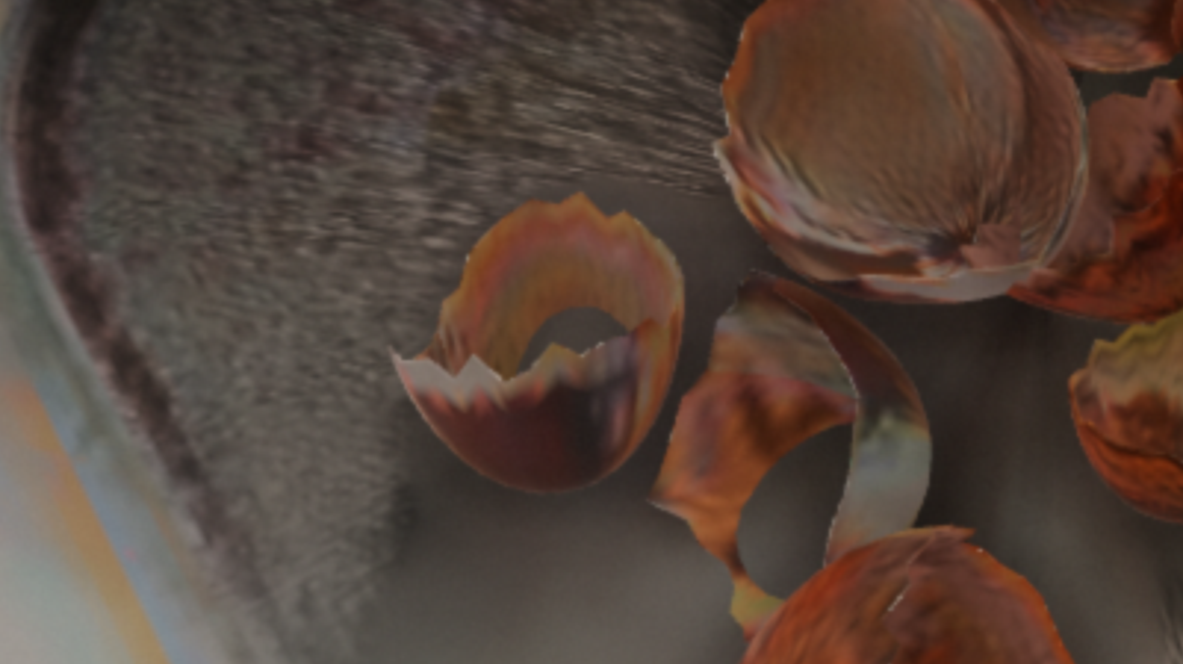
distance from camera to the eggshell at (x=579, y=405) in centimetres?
25.7
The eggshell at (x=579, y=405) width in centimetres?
4.5
